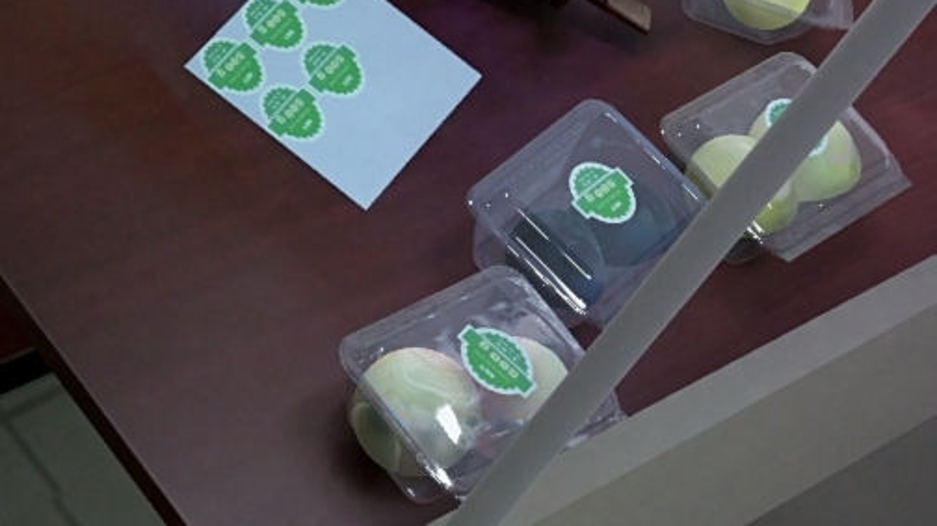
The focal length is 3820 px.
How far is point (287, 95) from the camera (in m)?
2.631
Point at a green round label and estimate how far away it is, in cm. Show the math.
Pixel: (489, 365)
Edges: (464, 328), (529, 393)
Apparent size = √((529 - 464)² + (393 - 328)²) = 92 px
True size ≈ 5.8 cm
Distance = focal length · true size / apparent size = 3820 · 5.8 / 92 = 240.8 cm
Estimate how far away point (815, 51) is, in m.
2.909
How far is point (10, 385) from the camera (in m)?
3.128
